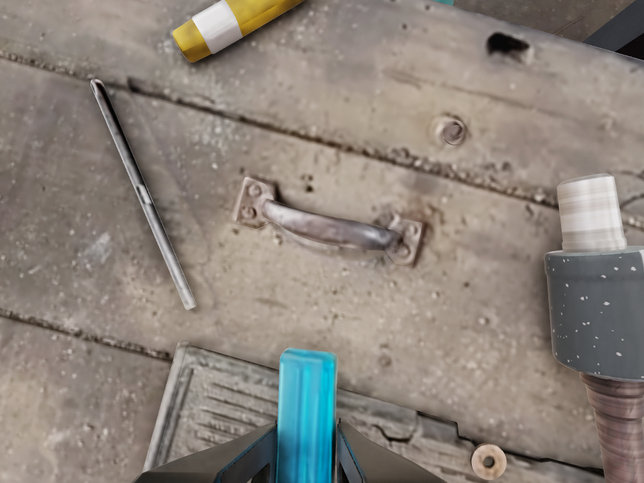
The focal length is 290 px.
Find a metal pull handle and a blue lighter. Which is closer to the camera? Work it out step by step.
Metal pull handle: pixel (397, 246), depth ≈ 15.1 cm
Blue lighter: pixel (302, 446), depth ≈ 11.3 cm
Compare the depths: 11.3 < 15.1
Answer: blue lighter
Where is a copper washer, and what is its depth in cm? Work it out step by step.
Position in the image: (494, 450)
Edge pixels: (488, 442), (488, 479)
Apparent size = 479 - 442 = 37 px
True size ≈ 1.9 cm
Depth = focal length * true size / apparent size = 290 * 1.9 / 37 = 14.9 cm
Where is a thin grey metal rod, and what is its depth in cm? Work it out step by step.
Position in the image: (158, 227)
Edge pixels: (94, 78), (191, 308)
Apparent size = sqrt((191 - 94)^2 + (308 - 78)^2) = 250 px
True size ≈ 13.2 cm
Depth = focal length * true size / apparent size = 290 * 13.2 / 250 = 15.3 cm
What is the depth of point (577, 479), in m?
0.151
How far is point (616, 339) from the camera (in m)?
0.119
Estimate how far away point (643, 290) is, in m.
0.117
